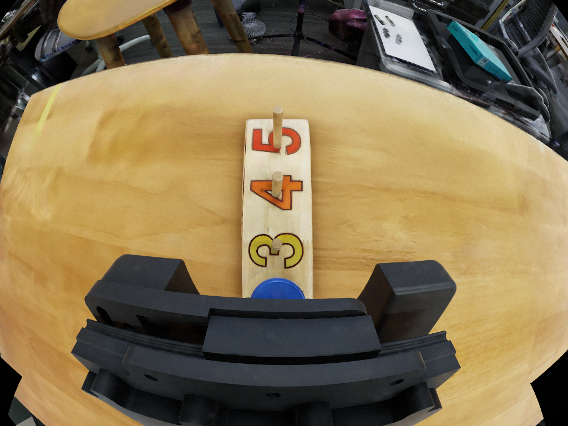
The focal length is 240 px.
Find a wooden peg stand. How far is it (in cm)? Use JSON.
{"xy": [288, 223], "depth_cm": 17.9}
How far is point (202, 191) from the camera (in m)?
0.194
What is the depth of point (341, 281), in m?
0.185
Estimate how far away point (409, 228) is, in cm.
19.3
